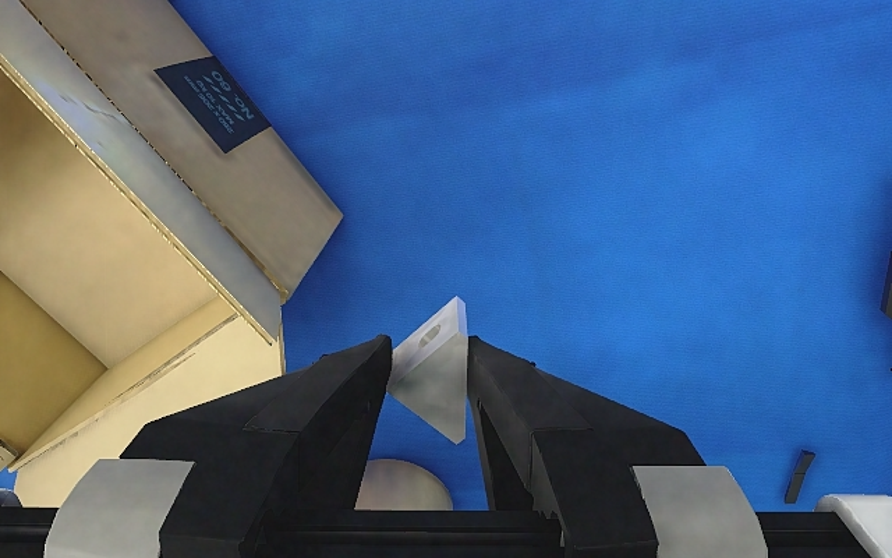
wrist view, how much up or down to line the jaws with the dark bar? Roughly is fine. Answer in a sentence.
The gripper's vertical error to the dark bar, expressed in its own frame, is 9 inches down.
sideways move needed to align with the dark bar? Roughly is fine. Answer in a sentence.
To line the gripper up with the dark bar, it needs to move 11 inches to the right.
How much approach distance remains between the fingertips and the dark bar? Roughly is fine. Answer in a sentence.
The remaining forward travel before the fingers are even with the dark bar is 6 inches.
